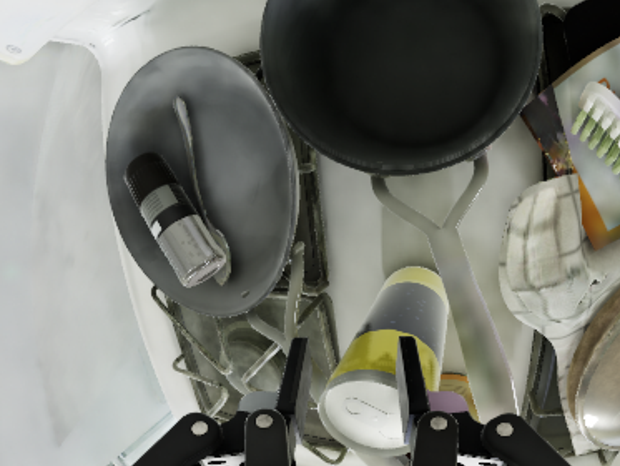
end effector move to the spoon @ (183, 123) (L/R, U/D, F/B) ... 14.8 cm to the left, 7.4 cm up, 17.0 cm forward
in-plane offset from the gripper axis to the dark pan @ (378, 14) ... 1.7 cm to the right, 15.8 cm up
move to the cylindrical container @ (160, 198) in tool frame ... 15.4 cm to the left, 2.1 cm up, 12.7 cm forward
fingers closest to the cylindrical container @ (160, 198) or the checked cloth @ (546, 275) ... the checked cloth
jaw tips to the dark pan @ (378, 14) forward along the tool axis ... 18.1 cm
